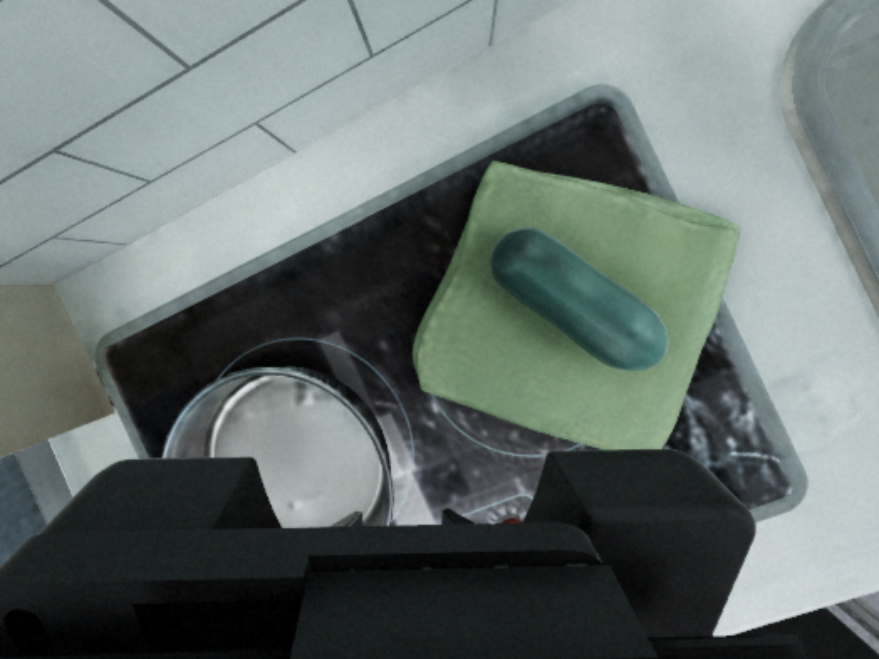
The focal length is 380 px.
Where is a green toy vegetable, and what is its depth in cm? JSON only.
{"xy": [596, 307], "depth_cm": 13.1}
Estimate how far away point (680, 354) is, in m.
0.15
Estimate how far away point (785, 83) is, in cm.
15.2
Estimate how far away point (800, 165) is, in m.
0.15
